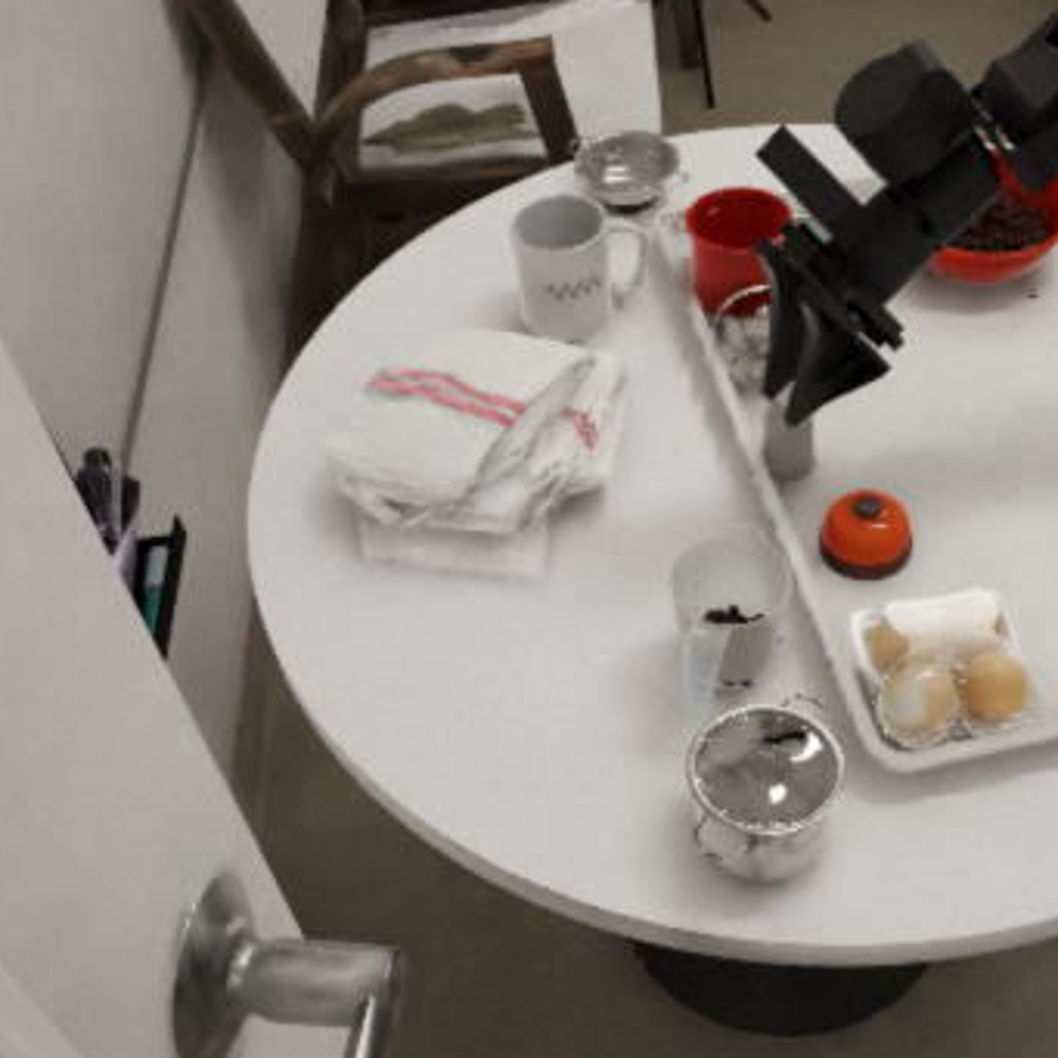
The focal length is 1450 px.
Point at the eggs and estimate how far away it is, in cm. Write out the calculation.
Pixel: (947, 628)
Edge pixels: (865, 682), (1023, 655)
Apparent size = √((1023 - 865)² + (682 - 655)²) = 160 px
Real size ≈ 10.3 cm
Depth = focal length × real size / apparent size = 1450 × 10.3 / 160 = 93.3 cm
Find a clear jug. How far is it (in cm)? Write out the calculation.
Pixel: (708, 575)
Edge pixels: (679, 630), (784, 618)
Apparent size = √((784 - 679)² + (630 - 618)²) = 106 px
Real size ≈ 7.1 cm
Depth = focal length × real size / apparent size = 1450 × 7.1 / 106 = 97.1 cm
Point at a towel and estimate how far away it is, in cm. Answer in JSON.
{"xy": [417, 442], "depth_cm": 110.0}
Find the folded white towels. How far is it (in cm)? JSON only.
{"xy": [516, 541], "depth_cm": 111.6}
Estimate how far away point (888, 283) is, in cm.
94.3
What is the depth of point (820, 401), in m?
1.01
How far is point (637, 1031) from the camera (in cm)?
163.9
